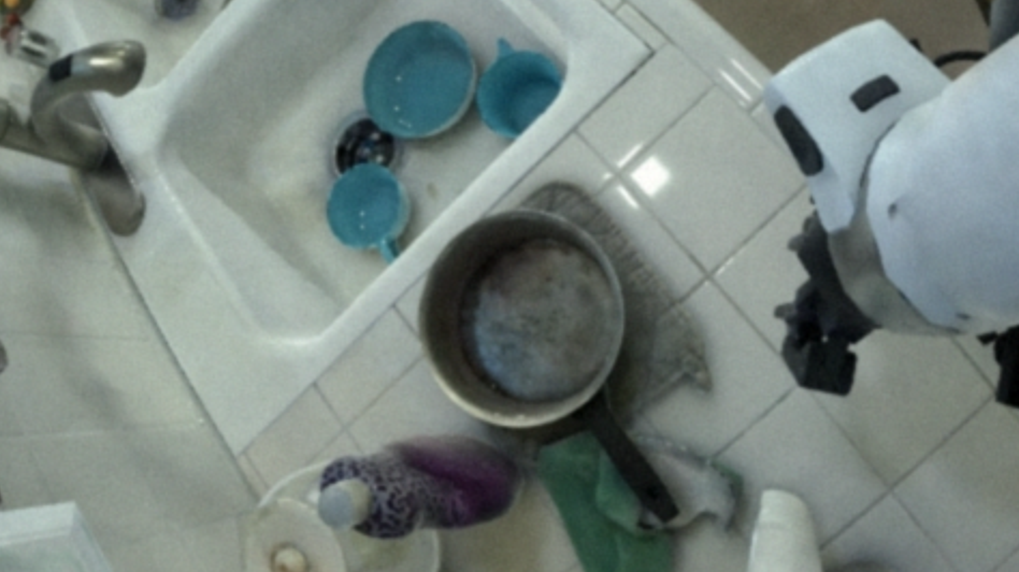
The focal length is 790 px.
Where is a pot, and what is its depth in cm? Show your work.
Location: (562, 325)
Opposite edges: (453, 401), (616, 359)
Apparent span = √((616 − 453)² + (401 − 359)²) = 168 px
Physical span ≈ 13.1 cm
Distance = focal length × physical span / apparent span = 790 × 13.1 / 168 = 61.6 cm
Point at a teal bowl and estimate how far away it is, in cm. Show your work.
Location: (403, 72)
Opposite edges: (419, 22), (419, 137)
Apparent span = 137 − 22 = 115 px
Physical span ≈ 14.1 cm
Distance = focal length × physical span / apparent span = 790 × 14.1 / 115 = 96.9 cm
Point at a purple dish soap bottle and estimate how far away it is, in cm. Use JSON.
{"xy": [390, 482], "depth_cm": 47.1}
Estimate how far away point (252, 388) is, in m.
0.753
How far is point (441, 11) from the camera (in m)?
0.950
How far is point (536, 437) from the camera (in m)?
0.632
